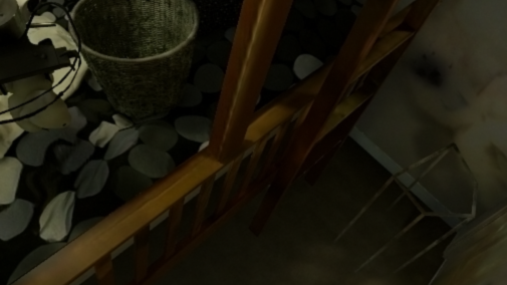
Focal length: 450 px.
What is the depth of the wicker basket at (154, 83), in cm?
98.7
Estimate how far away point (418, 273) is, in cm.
203.2
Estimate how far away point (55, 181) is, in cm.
103.0
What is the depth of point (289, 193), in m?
2.088
